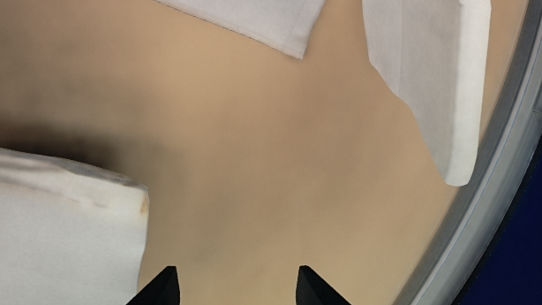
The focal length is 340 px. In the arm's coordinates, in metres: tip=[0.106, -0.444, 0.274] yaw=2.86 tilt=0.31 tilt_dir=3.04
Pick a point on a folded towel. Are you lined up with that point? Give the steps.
Folded towel: pixel (18, 249)
Where the gripper would land: (167, 130)
Error right in the image ≈ -0.129 m
Error up in the image ≈ -0.057 m
Image right, in the arm's axes = (cos(yaw), sin(yaw)) = (cos(2.86), sin(2.86)) = (-0.961, 0.278)
Image up, in the arm's axes = (-sin(yaw), cos(yaw)) = (-0.278, -0.961)
Move = error right · image right + error up · image up = -0.129 · (-0.961, 0.278) + (-0.057) · (-0.278, -0.961) = (0.140, 0.019) m
New position = tip + move = (0.106, -0.444) + (0.140, 0.019) = (0.246, -0.425) m
Length of the move = √(0.140² + 0.019²) = 0.141 m
Lined up (within 0.02 m)? 0.141 ≥ 0.02, so no
